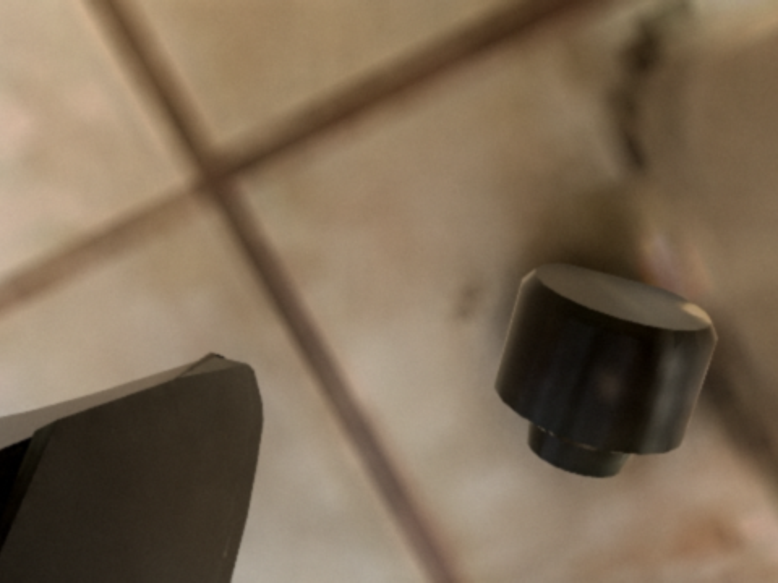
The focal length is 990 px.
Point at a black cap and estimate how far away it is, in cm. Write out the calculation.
Position in the image: (584, 332)
Endpoints: (502, 349), (696, 402)
Size in pixels = √((696 - 502)² + (402 - 349)²) = 201 px
True size ≈ 3.0 cm
Depth = focal length · true size / size in pixels = 990 · 3.0 / 201 = 14.8 cm
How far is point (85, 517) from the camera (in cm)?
7.6
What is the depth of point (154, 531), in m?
0.091
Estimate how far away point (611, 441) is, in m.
0.142
